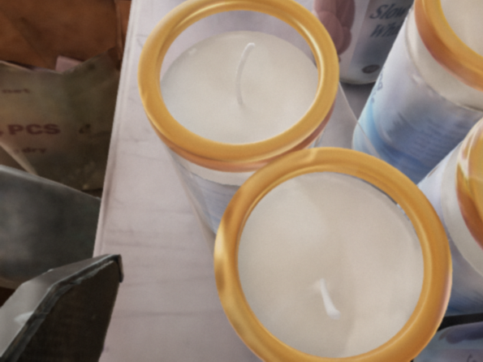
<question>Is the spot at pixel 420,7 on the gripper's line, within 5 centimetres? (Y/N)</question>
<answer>N</answer>
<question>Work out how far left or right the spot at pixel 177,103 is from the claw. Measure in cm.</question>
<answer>left 4 centimetres</answer>
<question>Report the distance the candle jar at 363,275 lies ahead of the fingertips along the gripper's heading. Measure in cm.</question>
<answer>4 centimetres</answer>
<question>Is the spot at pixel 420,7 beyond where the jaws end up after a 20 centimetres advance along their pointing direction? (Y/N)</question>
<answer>N</answer>
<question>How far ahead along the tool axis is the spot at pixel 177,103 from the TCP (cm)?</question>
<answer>8 centimetres</answer>
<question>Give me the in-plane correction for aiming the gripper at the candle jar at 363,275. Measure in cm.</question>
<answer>right 2 centimetres / down 3 centimetres</answer>
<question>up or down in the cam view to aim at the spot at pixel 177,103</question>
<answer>up</answer>
